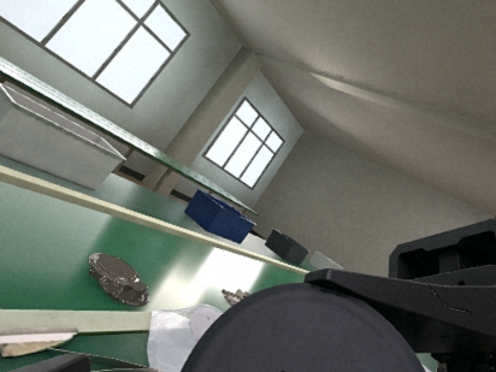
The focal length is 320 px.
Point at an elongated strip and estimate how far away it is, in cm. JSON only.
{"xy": [41, 340], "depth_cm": 32.0}
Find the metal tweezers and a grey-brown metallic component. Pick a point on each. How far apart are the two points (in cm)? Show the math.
Metal tweezers: pixel (134, 368), depth ≈ 36.3 cm
Grey-brown metallic component: pixel (105, 270), depth ≈ 50.3 cm
Gap in the image plane ≈ 12.9 cm
Depth gap = 50.3 − 36.3 = 14.0 cm
Straight-line distance = √(gap in the image plane² + depth gap²) = √(12.9² + 14.0²) = 19.0 cm
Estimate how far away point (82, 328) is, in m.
0.37
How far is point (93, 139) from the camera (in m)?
1.01
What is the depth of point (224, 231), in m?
1.42
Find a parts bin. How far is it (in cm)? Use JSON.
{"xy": [11, 117], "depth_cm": 69.7}
